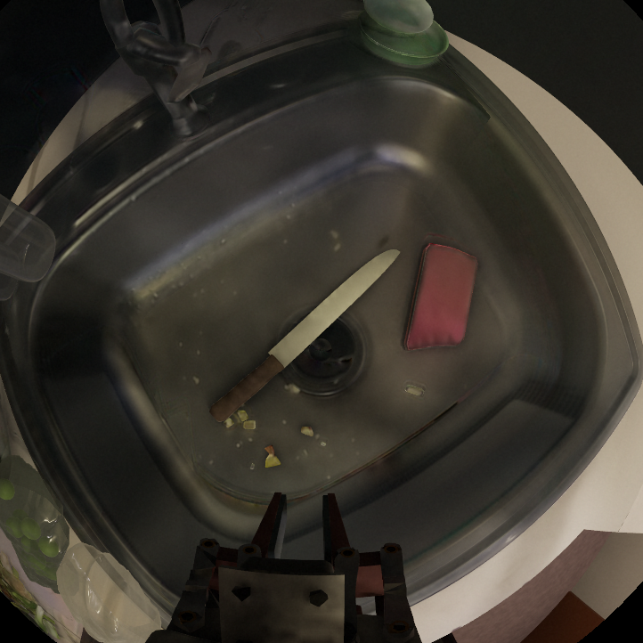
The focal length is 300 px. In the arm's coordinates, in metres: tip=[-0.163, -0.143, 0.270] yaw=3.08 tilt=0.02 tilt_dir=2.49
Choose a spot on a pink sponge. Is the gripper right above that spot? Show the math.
Pink sponge: pixel (450, 292)
Going straight down, the gripper lands at: (307, 430)
Offset right in the image ≈ 0.180 m
Offset up in the image ≈ 0.166 m
Image right, in the arm's axes = (cos(yaw), sin(yaw)) = (cos(3.08), sin(3.08)) = (-0.998, 0.062)
Image up, in the arm's axes = (-sin(yaw), cos(yaw)) = (-0.062, -0.998)
Move = offset right × image right + offset up × image up = 0.180 × (-0.998, 0.062) + 0.166 × (-0.062, -0.998) = (-0.190, -0.155) m
New position = tip + move = (-0.163, -0.143) + (-0.190, -0.155) = (-0.353, -0.298) m
Length of the move = √((-0.190)² + (-0.155)²) = 0.245 m
Lined up (within 0.02 m)? 0.245 ≥ 0.02, so no
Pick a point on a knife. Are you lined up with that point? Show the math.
Knife: pixel (284, 348)
Going straight down, the gripper lands at: (307, 430)
Offset right in the image ≈ -0.028 m
Offset up in the image ≈ 0.098 m
Image right, in the arm's axes = (cos(yaw), sin(yaw)) = (cos(3.08), sin(3.08)) = (-0.998, 0.062)
Image up, in the arm's axes = (-sin(yaw), cos(yaw)) = (-0.062, -0.998)
Move = offset right × image right + offset up × image up = -0.028 × (-0.998, 0.062) + 0.098 × (-0.062, -0.998) = (0.022, -0.100) m
New position = tip + move = (-0.163, -0.143) + (0.022, -0.100) = (-0.141, -0.243) m
Length of the move = √(0.022² + (-0.100)²) = 0.102 m
Lined up (within 0.02 m)? 0.102 ≥ 0.02, so no
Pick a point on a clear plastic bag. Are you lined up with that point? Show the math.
Clear plastic bag: pixel (105, 560)
Going straight down, the gripper lands at: (307, 430)
Offset right in the image ≈ -0.191 m
Offset up in the image ≈ -0.115 m
Image right, in the arm's axes = (cos(yaw), sin(yaw)) = (cos(3.08), sin(3.08)) = (-0.998, 0.062)
Image up, in the arm's axes = (-sin(yaw), cos(yaw)) = (-0.062, -0.998)
Move = offset right × image right + offset up × image up = -0.191 × (-0.998, 0.062) + (-0.115) × (-0.062, -0.998) = (0.198, 0.103) m
New position = tip + move = (-0.163, -0.143) + (0.198, 0.103) = (0.035, -0.040) m
Length of the move = √(0.198² + 0.103²) = 0.223 m
Lined up (within 0.02 m)? 0.223 ≥ 0.02, so no
